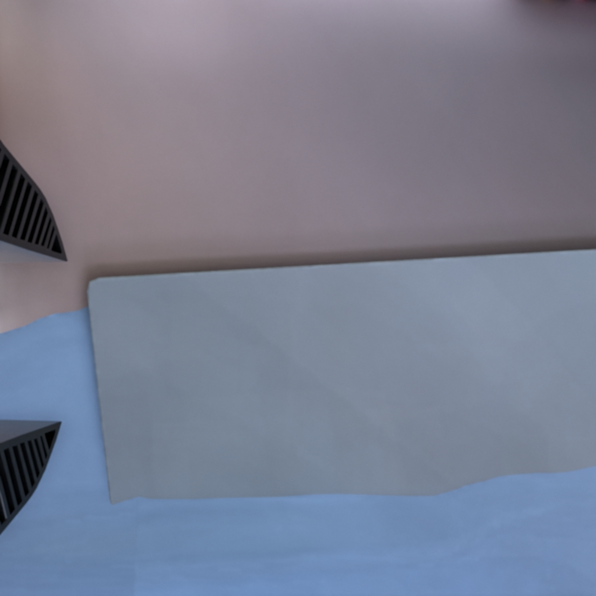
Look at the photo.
3D distance between the surface at (68,249) and the grey board at pixel (186,413) - 62 mm
sensor-to-surface at (305,173) distance - 230 mm
the grey board at pixel (186,413) depth value - 217 mm
the surface at (536,158) distance from viewpoint - 245 mm
the surface at (199,413) distance to camera - 218 mm
spatial distance the surface at (120,377) to the surface at (305,173) - 87 mm
